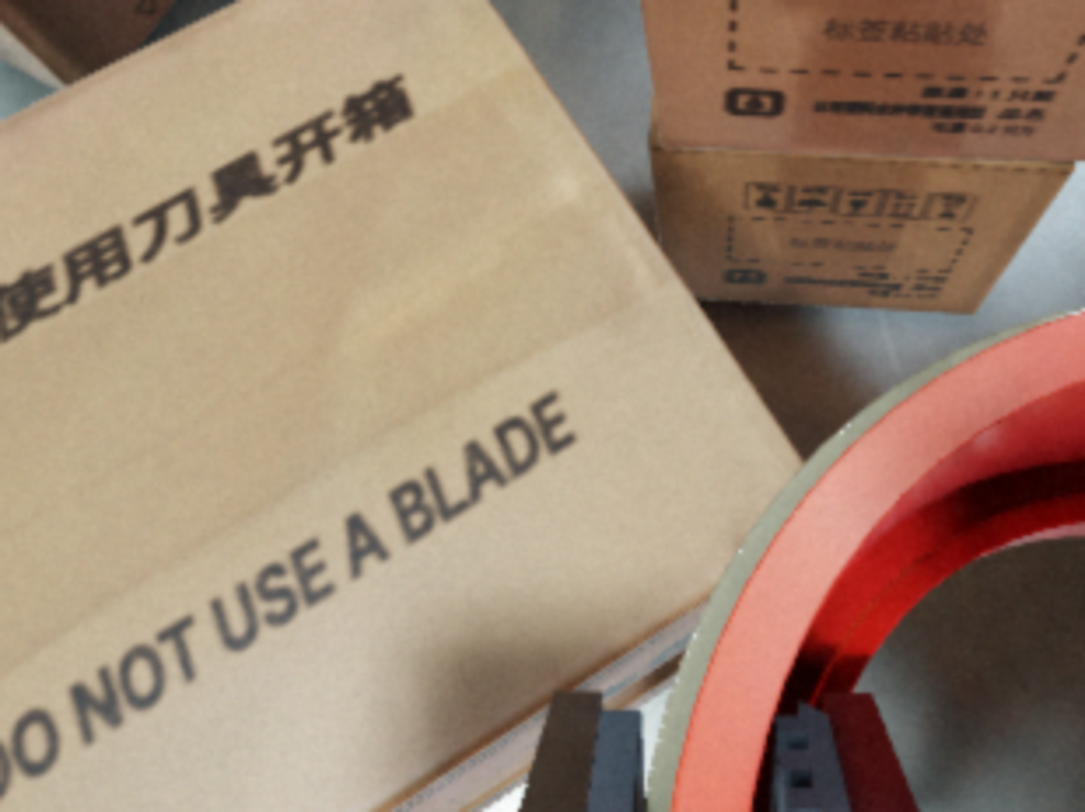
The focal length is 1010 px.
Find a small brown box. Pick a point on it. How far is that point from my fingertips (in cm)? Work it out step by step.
Where the fingertips would meet: at (712, 775), depth ≈ 7.5 cm
Small brown box: at (897, 215), depth ≈ 33.5 cm
Ahead = object depth - fingertip depth = 33.5 - 7.5 = 26.0 cm
Right of the fingertips ≈ 6.8 cm
Down from the fingertips ≈ -8.9 cm
Distance = sqrt(ahead^2 + right^2 + down^2) = sqrt(26.0^2 + 6.8^2 + (-8.9)^2) = 28.3 cm
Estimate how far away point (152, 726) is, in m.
0.142
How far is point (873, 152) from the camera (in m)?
0.299
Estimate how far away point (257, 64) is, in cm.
17.1
